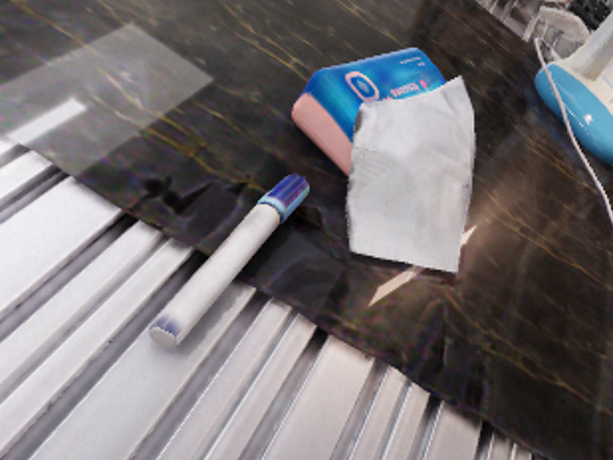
Question: Tell me the distance between the spot at column 90, row 453 and the blue tissue pack at pixel column 391, row 137. A rough figure will do. Reply in plain English.
Answer: From the spot at column 90, row 453 to the blue tissue pack at pixel column 391, row 137 it is 0.26m.

Question: Tell me the distance between the spot at column 443, row 185 and the spot at column 227, row 338. A rough figure will do. Reply in plain English.
Answer: From the spot at column 443, row 185 to the spot at column 227, row 338 it is 0.20m.

Question: Tell me the distance between the spot at column 280, row 199 and the spot at column 401, row 82. A rough figure will do. Reply in plain English.
Answer: From the spot at column 280, row 199 to the spot at column 401, row 82 it is 0.16m.

Question: Tell me the distance between the spot at column 225, row 310 and the spot at column 292, row 296. A rough figure will do. Reply in plain English.
Answer: From the spot at column 225, row 310 to the spot at column 292, row 296 it is 0.04m.

Question: State how much farther from the camera the blue tissue pack at pixel column 391, row 137 is than the spot at column 90, row 453. A rough figure will do. Reply in plain English.
Answer: The additional distance from the camera to the blue tissue pack at pixel column 391, row 137, beyond the spot at column 90, row 453, is 0.15m.

Question: How far does the spot at column 280, row 199 lie from the point of view of this shot? A rough figure will do. Reply in plain English.
Answer: From the lens, the spot at column 280, row 199 is about 0.41m away.

Question: Compute the depth of the spot at column 443, row 185 in camera coordinates. A rough figure will do. Reply in plain English.
Answer: From where the picture was taken, the spot at column 443, row 185 is about 0.47m away.

